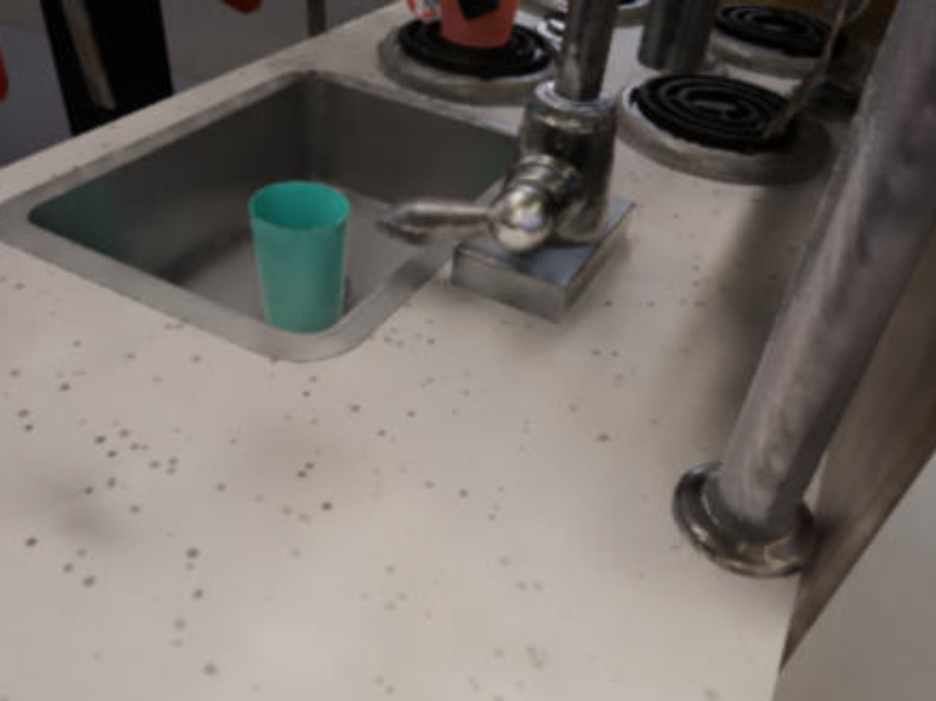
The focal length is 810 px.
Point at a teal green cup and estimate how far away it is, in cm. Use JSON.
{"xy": [316, 267], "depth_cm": 38.6}
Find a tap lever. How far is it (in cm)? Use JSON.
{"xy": [429, 218], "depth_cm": 31.9}
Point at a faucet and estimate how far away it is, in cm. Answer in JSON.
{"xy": [589, 69], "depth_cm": 30.6}
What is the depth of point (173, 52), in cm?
201.8
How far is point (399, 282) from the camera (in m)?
0.342
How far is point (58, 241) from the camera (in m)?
0.340
